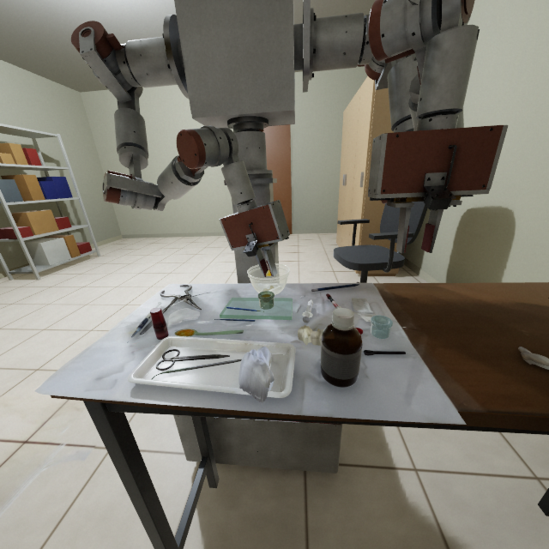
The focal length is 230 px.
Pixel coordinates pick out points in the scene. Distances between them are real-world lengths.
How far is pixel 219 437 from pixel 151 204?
0.810 metres

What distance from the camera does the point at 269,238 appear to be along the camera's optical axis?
520 mm

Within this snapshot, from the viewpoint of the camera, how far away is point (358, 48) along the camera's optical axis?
584 mm

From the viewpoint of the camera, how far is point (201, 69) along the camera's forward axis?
598 millimetres

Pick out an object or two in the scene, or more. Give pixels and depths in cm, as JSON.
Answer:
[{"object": "small translucent container", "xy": [377, 327], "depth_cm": 40.6}, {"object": "steel scissors", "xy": [178, 358], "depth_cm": 37.9}, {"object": "glass slab", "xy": [283, 308], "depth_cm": 50.5}, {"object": "crumpled white tissue", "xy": [257, 365], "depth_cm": 31.4}, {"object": "white tray", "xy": [230, 372], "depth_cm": 35.1}]

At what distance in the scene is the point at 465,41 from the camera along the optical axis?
0.264 m

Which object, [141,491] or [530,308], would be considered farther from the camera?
[530,308]

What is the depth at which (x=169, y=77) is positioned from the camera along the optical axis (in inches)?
25.93

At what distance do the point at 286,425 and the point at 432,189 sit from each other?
78.3cm

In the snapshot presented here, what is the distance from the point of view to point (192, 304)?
1.779ft

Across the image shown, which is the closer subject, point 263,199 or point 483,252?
point 263,199

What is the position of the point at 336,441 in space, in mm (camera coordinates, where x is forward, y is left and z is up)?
(770, -206, -554)

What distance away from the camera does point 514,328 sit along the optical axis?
16.65 inches

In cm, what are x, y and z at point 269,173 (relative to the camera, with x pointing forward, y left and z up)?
(72.6, 1.5, 31.6)

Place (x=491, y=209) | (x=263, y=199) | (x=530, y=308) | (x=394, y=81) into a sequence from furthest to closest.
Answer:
1. (x=491, y=209)
2. (x=263, y=199)
3. (x=394, y=81)
4. (x=530, y=308)

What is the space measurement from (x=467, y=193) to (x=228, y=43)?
2.123 ft

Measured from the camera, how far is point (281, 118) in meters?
0.690

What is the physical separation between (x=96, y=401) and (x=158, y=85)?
0.829 metres
